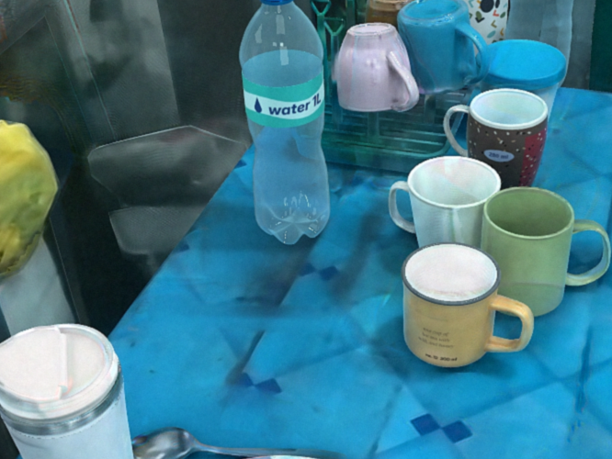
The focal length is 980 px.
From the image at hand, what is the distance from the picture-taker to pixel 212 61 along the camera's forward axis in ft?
5.318

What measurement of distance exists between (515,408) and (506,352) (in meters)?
0.067

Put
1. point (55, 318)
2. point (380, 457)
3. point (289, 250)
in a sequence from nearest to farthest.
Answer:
point (380, 457)
point (289, 250)
point (55, 318)

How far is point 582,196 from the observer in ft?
3.473

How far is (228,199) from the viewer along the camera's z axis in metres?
1.089

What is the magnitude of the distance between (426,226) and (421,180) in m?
0.056

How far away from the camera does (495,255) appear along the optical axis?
0.879 metres

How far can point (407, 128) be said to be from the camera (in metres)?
1.168

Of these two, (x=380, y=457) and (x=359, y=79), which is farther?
(x=359, y=79)

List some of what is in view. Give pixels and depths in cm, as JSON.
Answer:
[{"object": "blue mug", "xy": [446, 20], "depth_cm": 105.9}, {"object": "yellow mug", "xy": [459, 308], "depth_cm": 80.8}, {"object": "green mug", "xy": [541, 239], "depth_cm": 84.9}, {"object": "clear water bottle", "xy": [296, 98], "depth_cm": 90.1}]

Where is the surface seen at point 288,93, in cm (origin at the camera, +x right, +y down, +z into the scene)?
(-1.6, -12.5, 89.5)

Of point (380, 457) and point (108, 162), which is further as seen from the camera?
point (108, 162)

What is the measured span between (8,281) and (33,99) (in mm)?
1182

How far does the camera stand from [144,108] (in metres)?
1.925

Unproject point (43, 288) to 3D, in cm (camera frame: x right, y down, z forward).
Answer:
(-28.3, 6.4, 105.1)

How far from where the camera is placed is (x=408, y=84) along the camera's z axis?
103.1 centimetres

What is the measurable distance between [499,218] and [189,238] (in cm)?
32.6

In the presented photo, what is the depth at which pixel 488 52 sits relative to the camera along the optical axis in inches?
41.76
